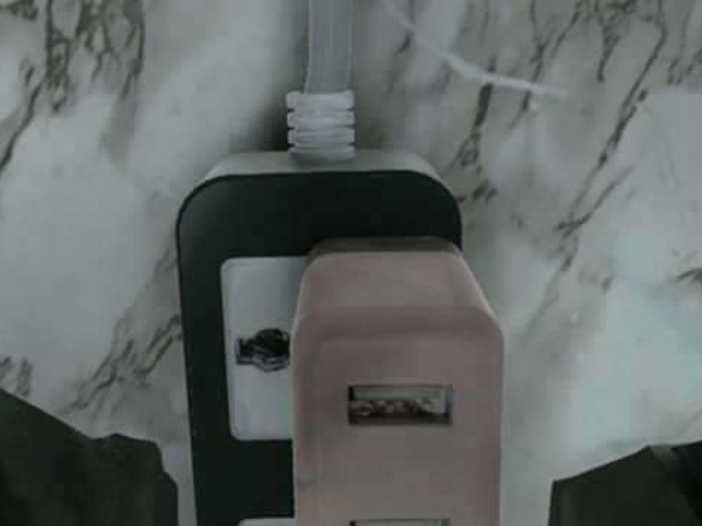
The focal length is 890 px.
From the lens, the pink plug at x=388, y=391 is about four inches away.
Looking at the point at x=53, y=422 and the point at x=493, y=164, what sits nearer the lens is the point at x=53, y=422.
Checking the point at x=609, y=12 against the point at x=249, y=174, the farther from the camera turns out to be the point at x=609, y=12.
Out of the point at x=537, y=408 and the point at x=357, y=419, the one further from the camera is the point at x=537, y=408.
